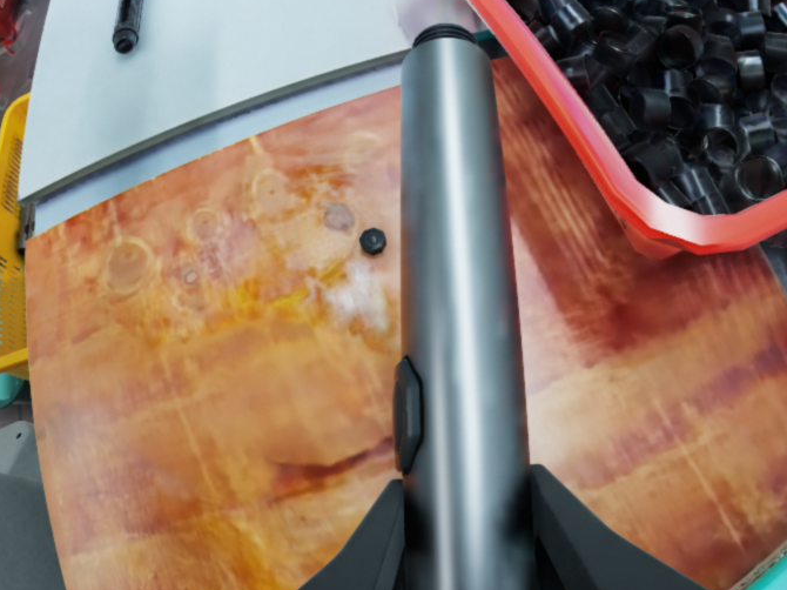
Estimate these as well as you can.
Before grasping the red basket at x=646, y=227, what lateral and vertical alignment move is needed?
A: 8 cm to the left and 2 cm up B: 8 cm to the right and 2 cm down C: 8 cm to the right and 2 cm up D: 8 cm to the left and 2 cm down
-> C: 8 cm to the right and 2 cm up
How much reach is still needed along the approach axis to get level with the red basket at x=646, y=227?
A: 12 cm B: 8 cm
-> A: 12 cm
